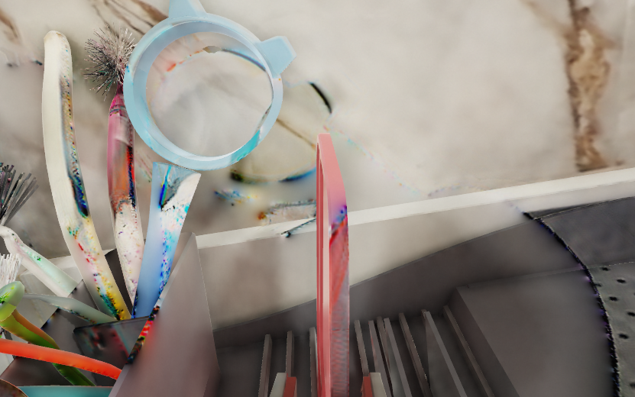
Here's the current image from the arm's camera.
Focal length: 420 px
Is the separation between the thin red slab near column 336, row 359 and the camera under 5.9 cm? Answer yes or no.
No

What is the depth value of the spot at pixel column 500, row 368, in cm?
26.7 cm

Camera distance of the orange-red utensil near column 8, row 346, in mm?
178 mm

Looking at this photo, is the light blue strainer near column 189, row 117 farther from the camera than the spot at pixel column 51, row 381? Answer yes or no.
Yes

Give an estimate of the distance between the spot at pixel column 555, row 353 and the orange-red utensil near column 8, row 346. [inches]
11.8 in

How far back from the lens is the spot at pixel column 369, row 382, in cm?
13.6 cm

